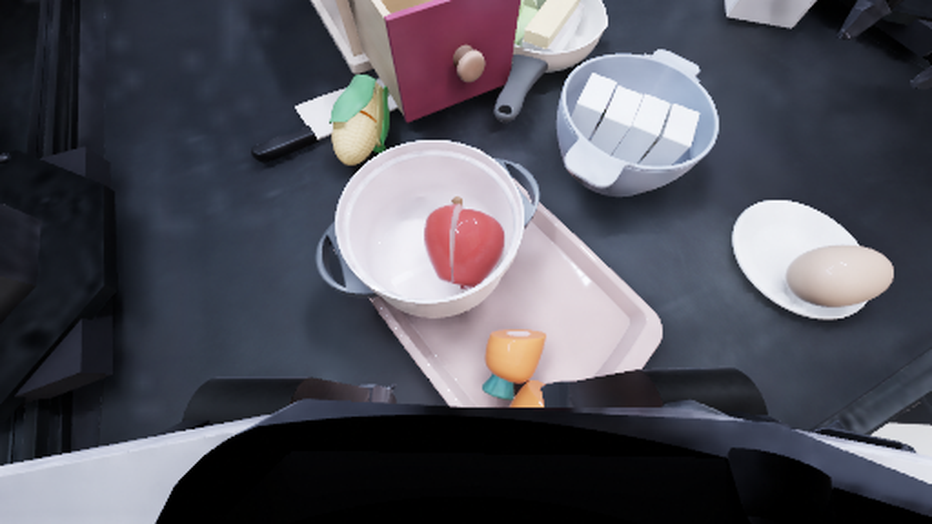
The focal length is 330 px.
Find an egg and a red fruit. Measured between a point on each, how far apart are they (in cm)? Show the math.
Egg: pixel (818, 279), depth ≈ 21.7 cm
Red fruit: pixel (455, 230), depth ≈ 20.3 cm
Gap in the image plane ≈ 24.1 cm
Depth gap = 21.7 - 20.3 = 1.4 cm
Straight-line distance = √(gap in the image plane² + depth gap²) = √(24.1² + 1.4²) = 24.1 cm
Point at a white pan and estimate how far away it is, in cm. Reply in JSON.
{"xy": [528, 73], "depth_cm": 29.7}
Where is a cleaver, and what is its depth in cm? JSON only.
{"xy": [319, 106], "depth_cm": 31.2}
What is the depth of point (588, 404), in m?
0.097
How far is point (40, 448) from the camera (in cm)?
19.1
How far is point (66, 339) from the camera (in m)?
0.199
